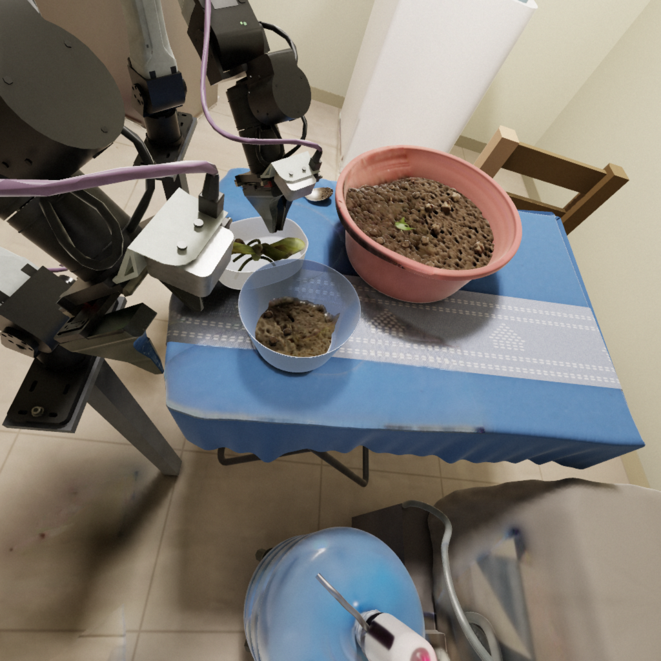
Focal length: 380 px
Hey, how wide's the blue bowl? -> I'd put it at 17 cm.
